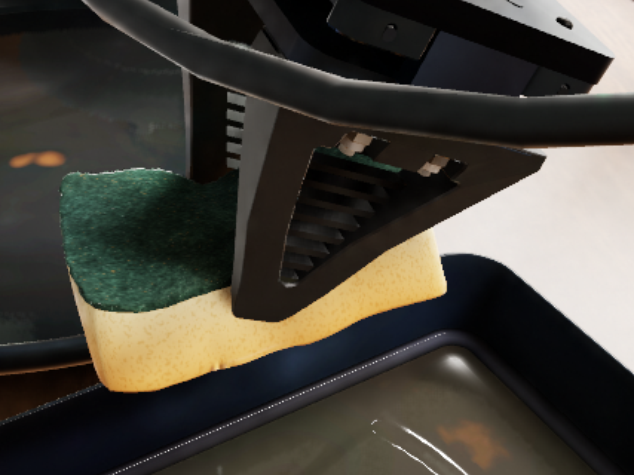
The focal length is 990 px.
what is distance between the spot at (582,88) and the spot at (25,235)
[cm] A rough figure will do.
Answer: Straight line: 31 centimeters.
Check whether the distance from the camera to the spot at (416,156) exceeds 10 centimeters.
Answer: Yes.
The spot at (610,404) is how far from the camera (cm)? A rough figure will do.
Answer: About 33 centimeters from the camera.
Give the depth of the spot at (253,55) relative to the camera. [cm] A rough figure will do.
Answer: About 13 centimeters from the camera.
camera to the spot at (25,235) longer than camera to the spot at (486,290)?
Answer: Yes.
The spot at (582,88) — depth (cm)? A rough figure will do.
Answer: It's about 20 centimeters away.
dist the spot at (416,156) to the spot at (486,290) (cm)? A rough figure will do.
Answer: About 17 centimeters apart.
Depth of the spot at (453,287) from the viewer (cm)? A rough figure will do.
Answer: 38 centimeters from the camera.
